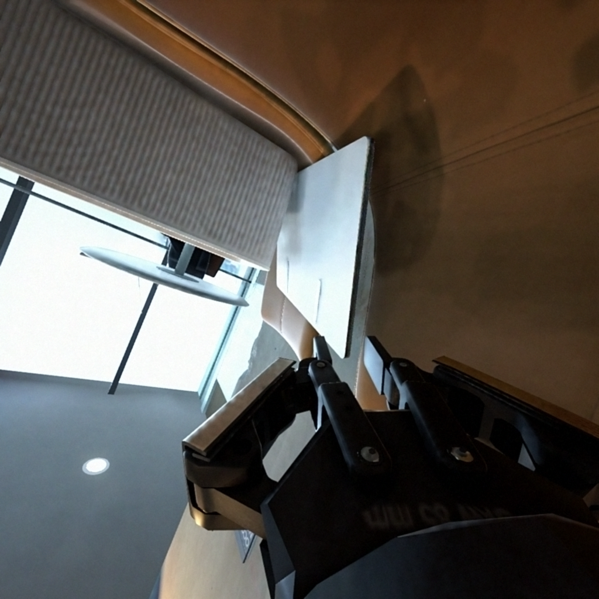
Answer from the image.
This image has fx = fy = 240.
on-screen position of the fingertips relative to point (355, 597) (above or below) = above
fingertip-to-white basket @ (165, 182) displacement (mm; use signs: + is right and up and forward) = -180, 135, 140
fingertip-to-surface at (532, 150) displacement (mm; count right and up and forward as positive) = 116, 128, 15
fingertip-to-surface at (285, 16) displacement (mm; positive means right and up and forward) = -41, 223, 55
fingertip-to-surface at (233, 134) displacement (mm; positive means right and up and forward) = -110, 195, 177
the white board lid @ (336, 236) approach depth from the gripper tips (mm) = 95
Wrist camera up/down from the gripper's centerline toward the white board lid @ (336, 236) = up
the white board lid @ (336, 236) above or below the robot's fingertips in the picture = above
